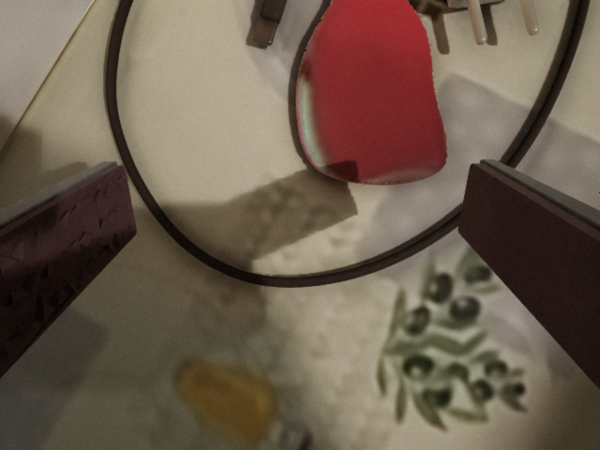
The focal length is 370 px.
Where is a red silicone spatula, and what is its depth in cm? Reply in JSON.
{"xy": [340, 82], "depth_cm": 13.9}
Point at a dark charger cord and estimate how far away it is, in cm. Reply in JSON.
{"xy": [150, 204], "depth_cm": 14.0}
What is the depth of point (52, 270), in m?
0.066
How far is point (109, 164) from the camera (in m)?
0.091
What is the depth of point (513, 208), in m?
0.074
